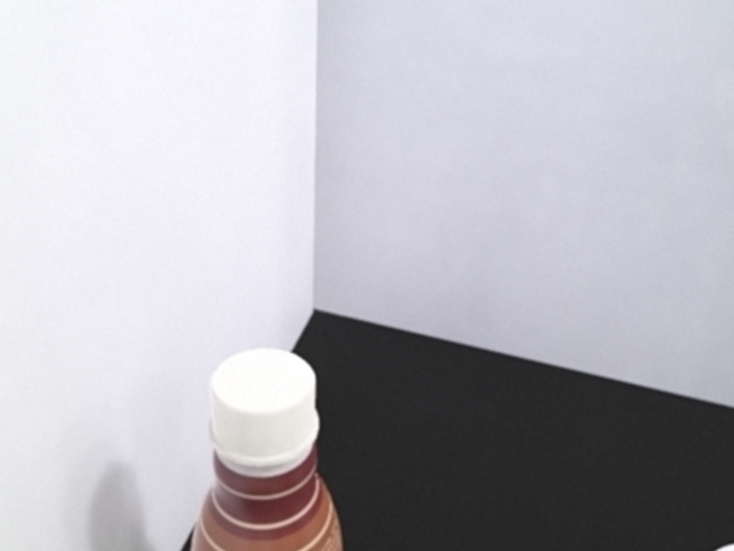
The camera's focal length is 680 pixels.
range to the surface at (92, 483) (cm)	26.5
the surface at (48, 44) camera distance (cm)	20.0
lens-to-surface at (436, 443) distance (cm)	44.4
range to the surface at (189, 234) (cm)	31.5
the surface at (7, 500) camera depth (cm)	21.4
sensor-to-surface at (586, 262) distance (cm)	47.8
the surface at (139, 115) depth (cm)	25.6
